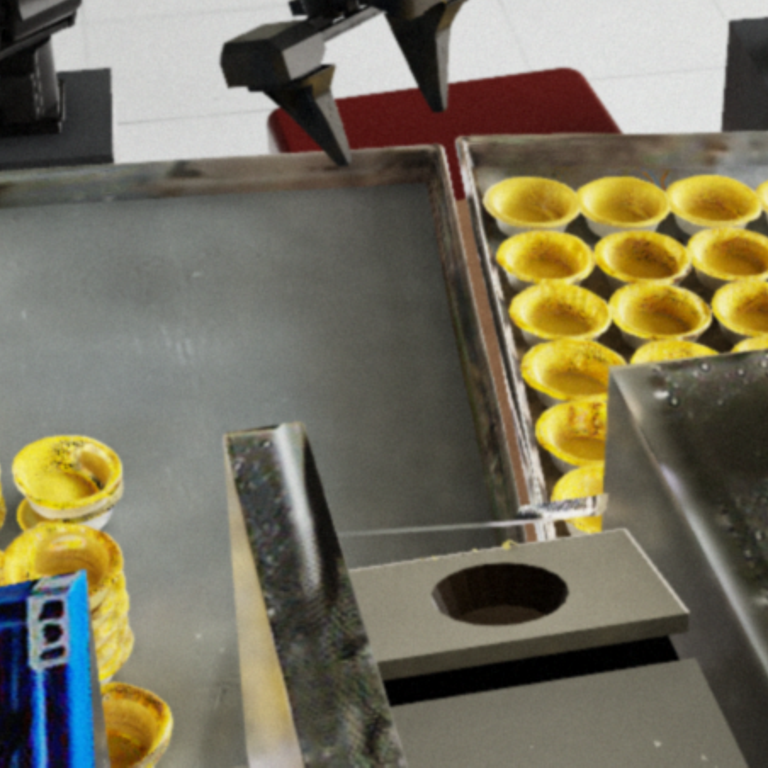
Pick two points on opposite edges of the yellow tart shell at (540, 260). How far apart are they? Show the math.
Physical span ~ 6.3 cm
Opposite edges: (501, 265), (594, 254)
Apparent span = sqrt((594 - 501)**2 + (265 - 254)**2) = 94 px
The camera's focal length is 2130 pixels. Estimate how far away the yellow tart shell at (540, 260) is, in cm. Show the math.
Distance from the camera = focal length * physical span / apparent span = 2130 * 6.3 / 94 = 142.8 cm
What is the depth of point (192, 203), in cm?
151.7
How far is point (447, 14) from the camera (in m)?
1.37
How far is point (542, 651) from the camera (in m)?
0.80
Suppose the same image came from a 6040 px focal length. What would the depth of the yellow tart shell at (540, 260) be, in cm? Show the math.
Distance from the camera = focal length * physical span / apparent span = 6040 * 6.3 / 94 = 404.8 cm
